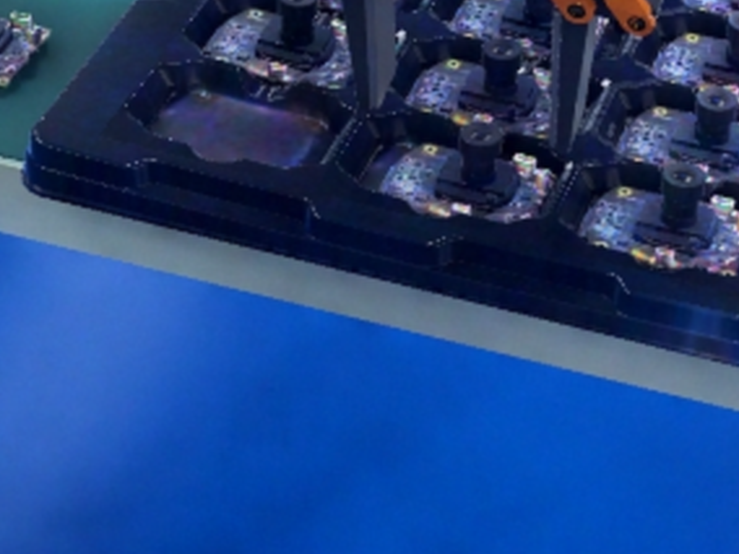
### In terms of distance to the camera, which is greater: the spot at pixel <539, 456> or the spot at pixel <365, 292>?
The spot at pixel <539, 456>.

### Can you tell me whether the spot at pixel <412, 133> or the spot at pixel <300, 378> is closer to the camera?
The spot at pixel <412, 133>.

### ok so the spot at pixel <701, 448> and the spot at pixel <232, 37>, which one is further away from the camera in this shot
The spot at pixel <701, 448>.

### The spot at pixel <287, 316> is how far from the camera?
193 cm.

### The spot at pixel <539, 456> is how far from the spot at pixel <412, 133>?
100 cm.

